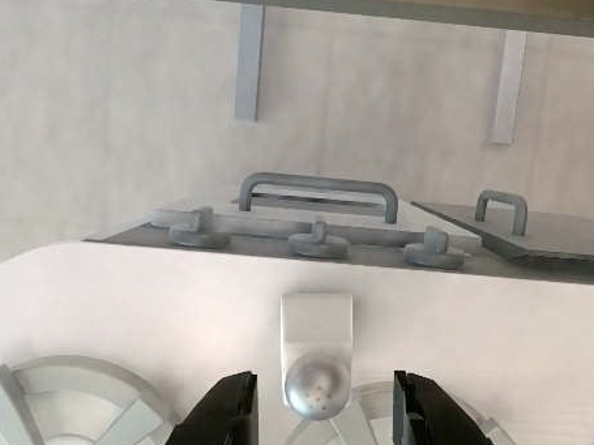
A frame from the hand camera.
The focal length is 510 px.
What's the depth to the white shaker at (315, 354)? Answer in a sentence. That's 19 centimetres.
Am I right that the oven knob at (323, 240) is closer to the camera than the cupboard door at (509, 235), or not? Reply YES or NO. YES
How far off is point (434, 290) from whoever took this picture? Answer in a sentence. It's about 26 centimetres away.
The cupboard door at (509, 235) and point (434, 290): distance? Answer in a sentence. It's about 15 centimetres.
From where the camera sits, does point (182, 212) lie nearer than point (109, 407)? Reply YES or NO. NO
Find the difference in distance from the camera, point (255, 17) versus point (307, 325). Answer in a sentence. It's 48 centimetres deeper.
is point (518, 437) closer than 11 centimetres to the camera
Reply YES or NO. NO
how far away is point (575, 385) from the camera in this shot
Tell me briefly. Estimated at 26 centimetres.
